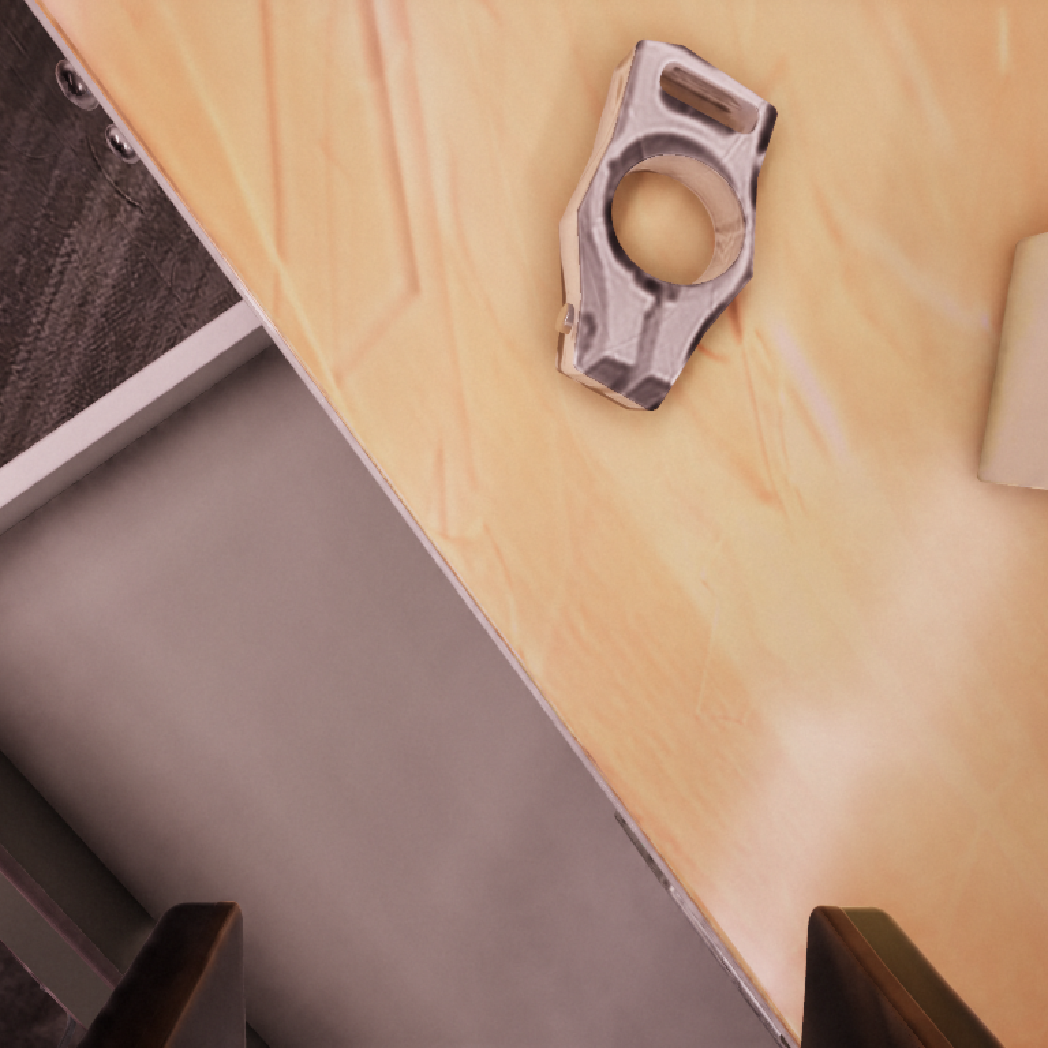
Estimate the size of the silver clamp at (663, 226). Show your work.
Physical size ≈ 5.4 cm
Endpoints: (603, 396), (719, 69)
Size in pixels = √((719 - 603)² + (396 - 69)²) = 347 px
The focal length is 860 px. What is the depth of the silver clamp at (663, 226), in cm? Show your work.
Distance = focal length × physical size / size in pixels = 860 × 5.4 / 347 = 13.4 cm
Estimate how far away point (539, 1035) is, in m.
0.39
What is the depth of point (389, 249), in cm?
14.3
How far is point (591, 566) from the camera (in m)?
0.15
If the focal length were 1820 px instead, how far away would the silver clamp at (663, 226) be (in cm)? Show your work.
Distance = focal length × physical size / size in pixels = 1820 × 5.4 / 347 = 28.3 cm
